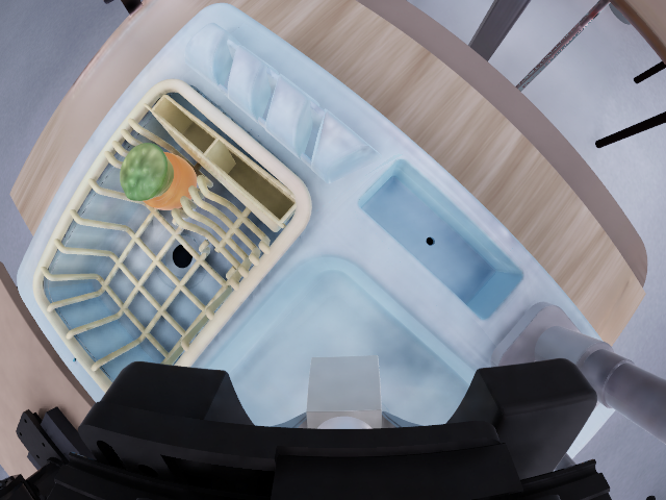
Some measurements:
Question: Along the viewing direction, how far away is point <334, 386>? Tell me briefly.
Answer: The photo places point <334, 386> at a depth of 14.2 centimeters.

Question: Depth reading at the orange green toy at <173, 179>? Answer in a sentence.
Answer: The orange green toy at <173, 179> lies at roughly 18.4 centimeters from the camera.

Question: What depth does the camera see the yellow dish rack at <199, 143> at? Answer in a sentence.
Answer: The photo places the yellow dish rack at <199, 143> at a depth of 21.3 centimeters.

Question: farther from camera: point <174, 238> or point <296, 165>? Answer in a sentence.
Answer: Of point <174, 238> and point <296, 165>, the one sitting further away is point <174, 238>.

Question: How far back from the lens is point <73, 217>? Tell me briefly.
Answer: Point <73, 217> appears at a camera distance of 17.8 centimeters.

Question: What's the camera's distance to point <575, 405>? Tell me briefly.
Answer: In camera coordinates, point <575, 405> has a depth of 4.0 centimeters.

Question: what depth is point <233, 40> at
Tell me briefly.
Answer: Point <233, 40> sits 16.8 centimeters from the camera.

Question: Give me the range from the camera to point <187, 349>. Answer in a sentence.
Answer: Seen from the camera, point <187, 349> lies at a depth of 17.4 centimeters.

